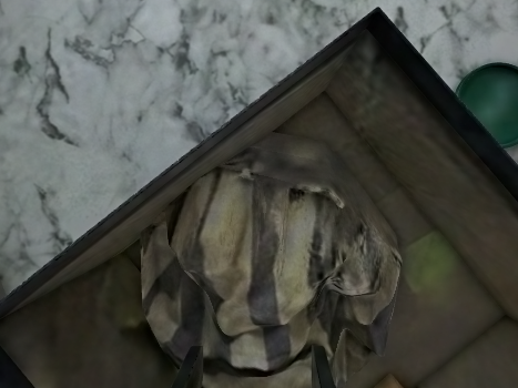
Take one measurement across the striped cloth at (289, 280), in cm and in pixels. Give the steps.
Real size ≈ 21.9 cm
Endpoints: (174, 364), (381, 214)
Size in the image = √((381 - 174)² + (364 - 214)²) = 256 px
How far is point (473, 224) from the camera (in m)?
0.18
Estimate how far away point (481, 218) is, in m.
0.17
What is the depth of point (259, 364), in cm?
15.8
